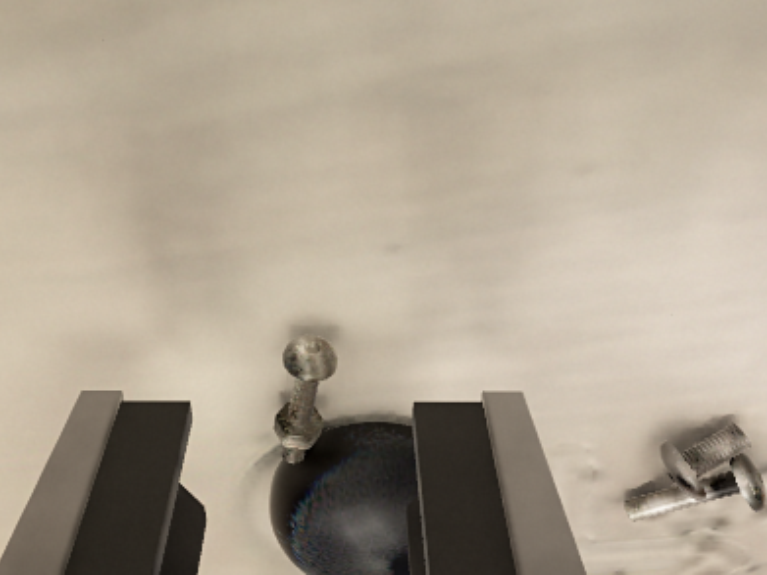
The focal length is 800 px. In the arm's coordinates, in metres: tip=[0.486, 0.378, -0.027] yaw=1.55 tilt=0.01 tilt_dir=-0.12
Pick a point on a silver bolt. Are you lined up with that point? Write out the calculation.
Silver bolt: pixel (303, 354)
Where the gripper would land: (310, 361)
Gap right in the picture ≈ -0.001 m
Gap up in the picture ≈ 0.000 m
Picture right, in the arm's axes = (cos(yaw), sin(yaw)) = (cos(1.55), sin(1.55)) = (0.021, 1.000)
Picture up, in the arm's axes = (-sin(yaw), cos(yaw)) = (-1.000, 0.021)
Move = gap right * picture right + gap up * picture up = -0.001 * (0.021, 1.000) + 0.000 * (-1.000, 0.021) = (0.000, -0.001) m
Goal = tip + move = (0.486, 0.378) + (0.000, -0.001) = (0.486, 0.377) m
Distance to move = sqrt(0.000^2 + (-0.001)^2) = 0.001 m
Lined up (within 0.02 m)? 0.001 < 0.02, so yes
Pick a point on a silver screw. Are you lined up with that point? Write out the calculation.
Silver screw: pixel (728, 481)
Where the gripper would land: (310, 361)
Gap right in the picture ≈ 0.062 m
Gap up in the picture ≈ -0.026 m
Picture right, in the arm's axes = (cos(yaw), sin(yaw)) = (cos(1.55), sin(1.55)) = (0.021, 1.000)
Picture up, in the arm's axes = (-sin(yaw), cos(yaw)) = (-1.000, 0.021)
Move = gap right * picture right + gap up * picture up = 0.062 * (0.021, 1.000) + (-0.026) * (-1.000, 0.021) = (0.027, 0.061) m
Goal = tip + move = (0.486, 0.378) + (0.027, 0.061) = (0.513, 0.439) m
Distance to move = sqrt(0.027^2 + 0.061^2) = 0.067 m
Lined up (within 0.02 m)? 0.067 >= 0.02, so no
